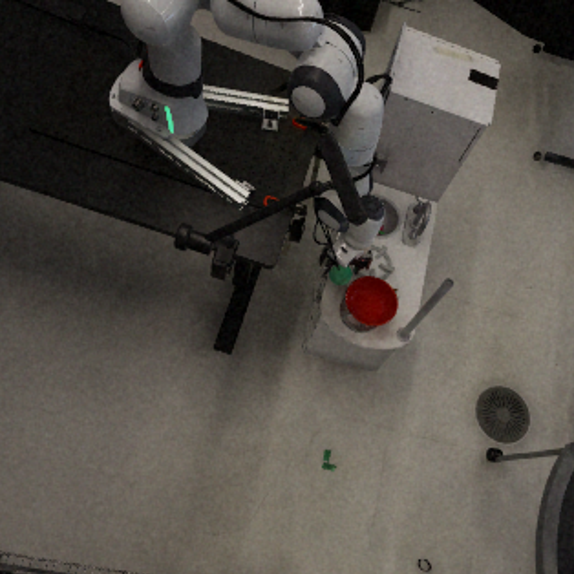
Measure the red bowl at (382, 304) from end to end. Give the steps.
Physical size ~ 15.7 cm
Edges: (345, 300), (398, 300)
Size in pixels = 398 - 345 = 53 px
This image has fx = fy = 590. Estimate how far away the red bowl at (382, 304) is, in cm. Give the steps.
Distance = focal length * physical size / size in pixels = 590 * 15.7 / 53 = 174.8 cm
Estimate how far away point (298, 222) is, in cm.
148.6
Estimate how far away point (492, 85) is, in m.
1.70
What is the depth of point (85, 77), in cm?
144.4
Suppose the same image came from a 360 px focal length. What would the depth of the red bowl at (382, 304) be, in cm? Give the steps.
Distance = focal length * physical size / size in pixels = 360 * 15.7 / 53 = 106.6 cm
